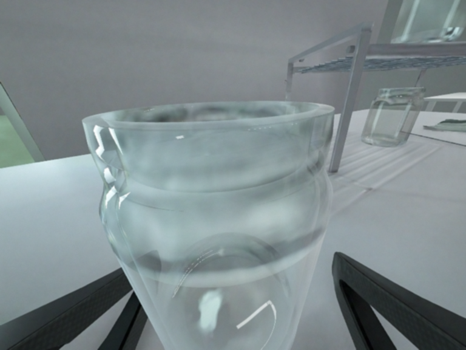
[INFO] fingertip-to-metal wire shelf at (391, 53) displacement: right by 6.5 inches / up by 5.8 inches / forward by 6.4 inches
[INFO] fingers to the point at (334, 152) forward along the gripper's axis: 6.8 inches
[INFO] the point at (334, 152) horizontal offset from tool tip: right by 5.1 inches
